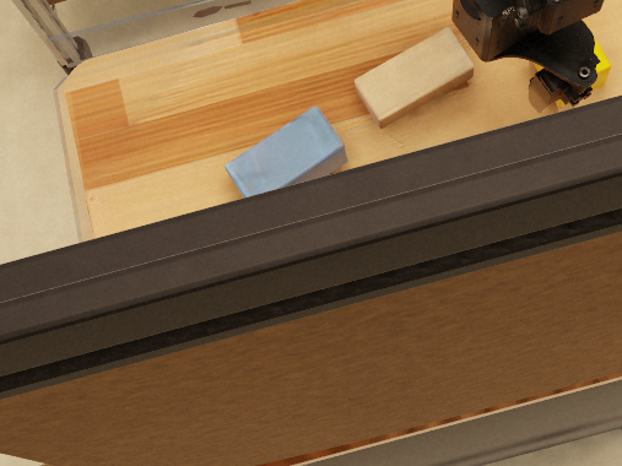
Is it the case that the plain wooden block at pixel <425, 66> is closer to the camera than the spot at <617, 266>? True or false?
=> false
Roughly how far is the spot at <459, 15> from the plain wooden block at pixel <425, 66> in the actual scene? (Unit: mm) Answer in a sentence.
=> A string stretched from the spot at <459, 15> to the plain wooden block at pixel <425, 66> would measure 116 mm.
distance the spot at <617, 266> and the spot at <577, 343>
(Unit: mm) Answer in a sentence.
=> A string stretched from the spot at <617, 266> to the spot at <577, 343> would measure 144 mm.
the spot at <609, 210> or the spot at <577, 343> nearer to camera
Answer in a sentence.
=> In this photo, of the spot at <609, 210> and the spot at <577, 343>, the one closer to the camera is the spot at <609, 210>.
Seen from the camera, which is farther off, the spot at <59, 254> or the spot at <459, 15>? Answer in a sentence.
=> Between the spot at <59, 254> and the spot at <459, 15>, the greater distance from the camera belongs to the spot at <459, 15>.
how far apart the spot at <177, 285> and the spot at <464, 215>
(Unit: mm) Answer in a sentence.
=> The spot at <464, 215> lies at a distance from the spot at <177, 285> of about 63 mm.
